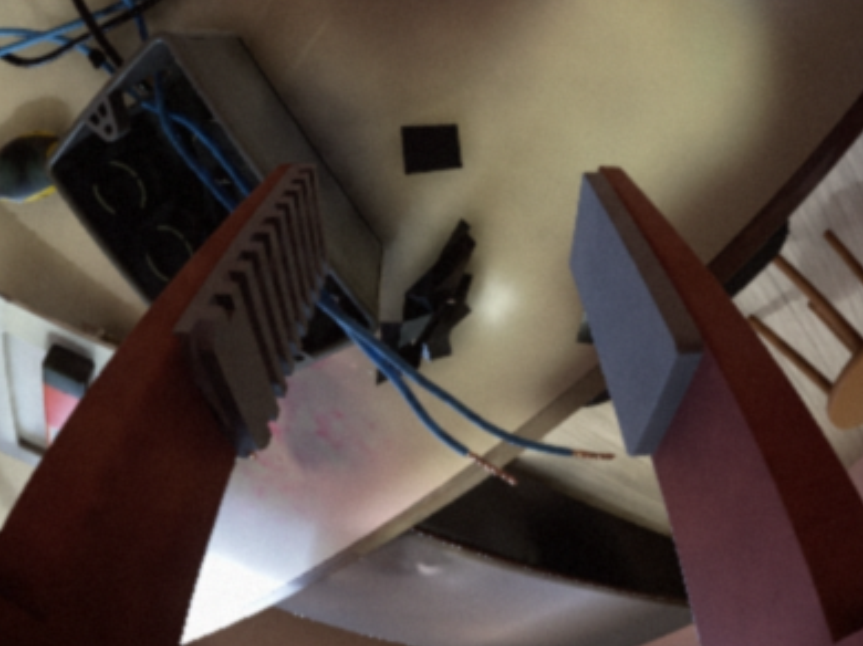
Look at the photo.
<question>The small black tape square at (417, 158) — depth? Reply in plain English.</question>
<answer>The small black tape square at (417, 158) is at a depth of 6.3 inches.</answer>
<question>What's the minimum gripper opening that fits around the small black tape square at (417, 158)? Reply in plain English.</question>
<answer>The span of the small black tape square at (417, 158) from edge to edge is 0.8 inches.</answer>
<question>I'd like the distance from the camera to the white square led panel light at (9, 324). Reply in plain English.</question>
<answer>The estimated depth of the white square led panel light at (9, 324) from the camera is 6.1 inches.</answer>
